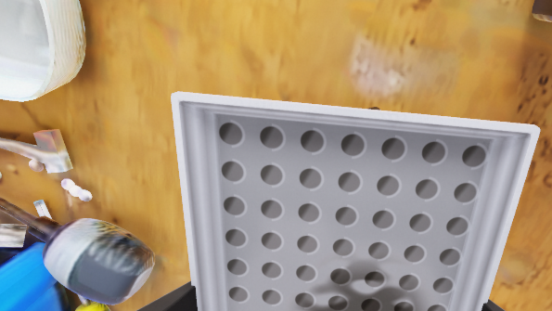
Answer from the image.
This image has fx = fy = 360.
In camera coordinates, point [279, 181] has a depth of 97 mm.
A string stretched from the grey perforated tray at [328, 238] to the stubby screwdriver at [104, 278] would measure 145 mm.
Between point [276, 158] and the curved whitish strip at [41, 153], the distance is 170 mm.
